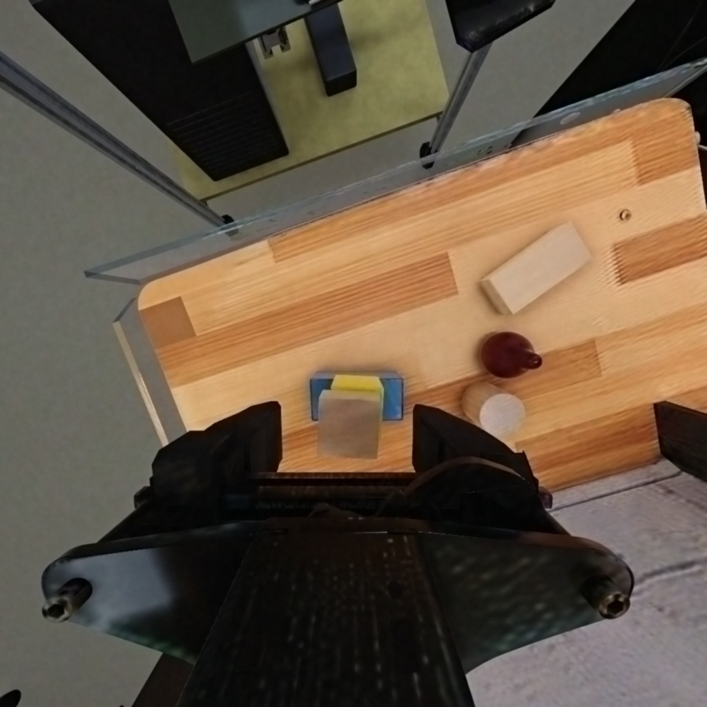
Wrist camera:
Prompt: What's nearer the camera in this picture, the light wooden cylinder or the light wooden block located at (x=357, y=411)?
Response: the light wooden block

Prompt: I'm about to grab the light wooden block located at (x=357, y=411). How wide is it?
Response: Maybe 2.9 cm.

